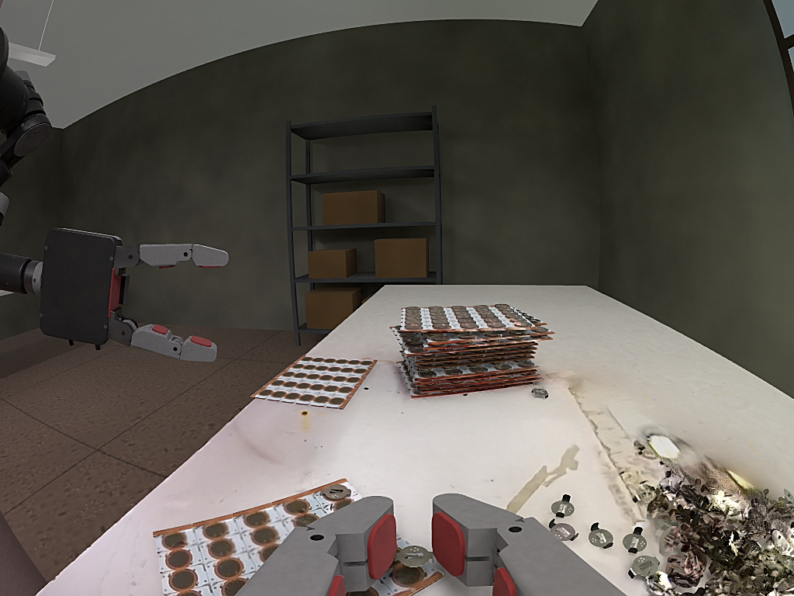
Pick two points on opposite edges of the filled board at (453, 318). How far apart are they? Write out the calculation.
True span ~ 14.8 cm
Edge pixels: (401, 319), (524, 317)
Span in the image = sqrt((524 - 401)**2 + (319 - 317)**2) = 123 px
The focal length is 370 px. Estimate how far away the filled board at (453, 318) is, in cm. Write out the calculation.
Distance from the camera = focal length * true span / span in the image = 370 * 14.8 / 123 = 44.5 cm
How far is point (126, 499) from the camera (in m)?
1.037
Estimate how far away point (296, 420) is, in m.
0.355
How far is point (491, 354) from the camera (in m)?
0.425
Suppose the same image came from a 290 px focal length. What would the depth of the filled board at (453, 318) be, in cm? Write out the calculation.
Distance from the camera = focal length * true span / span in the image = 290 * 14.8 / 123 = 34.9 cm
